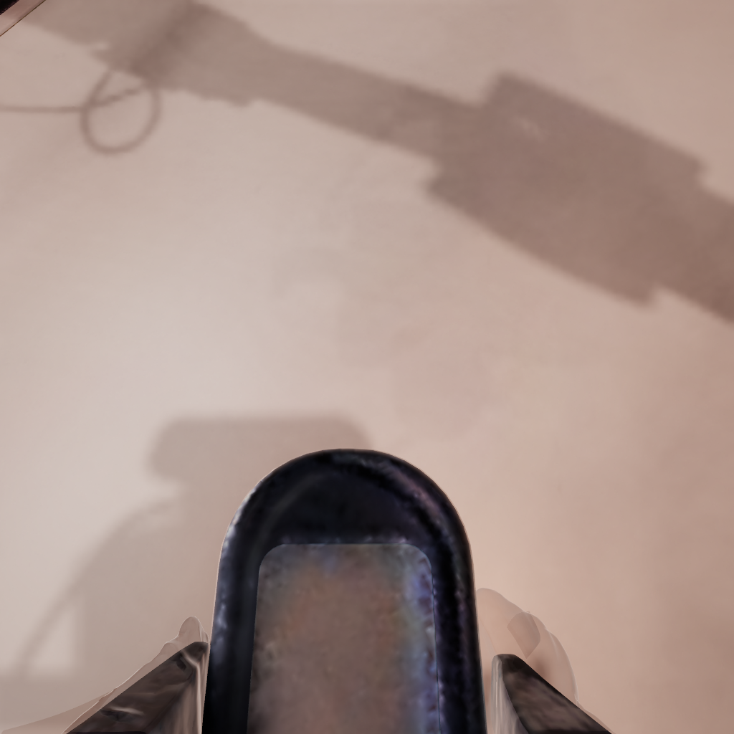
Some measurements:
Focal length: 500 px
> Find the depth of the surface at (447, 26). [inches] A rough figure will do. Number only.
12
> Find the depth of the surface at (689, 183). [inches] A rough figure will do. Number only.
10
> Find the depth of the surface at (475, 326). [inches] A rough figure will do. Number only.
9
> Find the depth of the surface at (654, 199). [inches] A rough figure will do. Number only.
10
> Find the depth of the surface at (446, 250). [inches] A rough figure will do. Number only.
9
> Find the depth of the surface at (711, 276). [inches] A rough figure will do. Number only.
9
